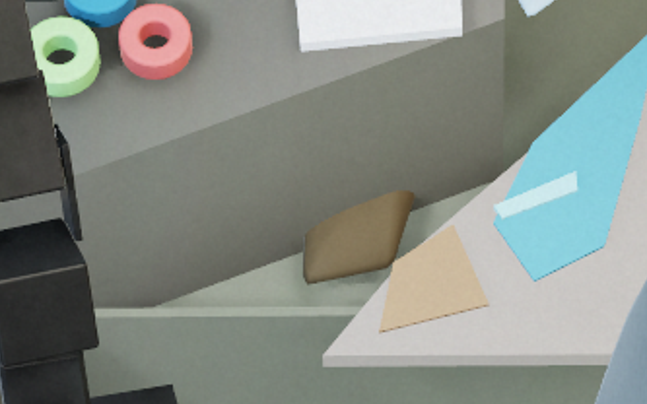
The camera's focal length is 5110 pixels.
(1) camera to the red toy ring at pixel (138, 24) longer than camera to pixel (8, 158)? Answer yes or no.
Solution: Yes.
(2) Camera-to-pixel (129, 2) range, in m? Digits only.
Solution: 2.46
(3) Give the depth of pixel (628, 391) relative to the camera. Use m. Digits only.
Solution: 1.96
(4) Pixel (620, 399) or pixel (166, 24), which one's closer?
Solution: pixel (620, 399)
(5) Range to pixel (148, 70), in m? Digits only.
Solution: 2.44
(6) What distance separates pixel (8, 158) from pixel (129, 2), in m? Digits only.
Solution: 0.57
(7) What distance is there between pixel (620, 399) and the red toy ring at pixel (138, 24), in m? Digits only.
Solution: 0.54
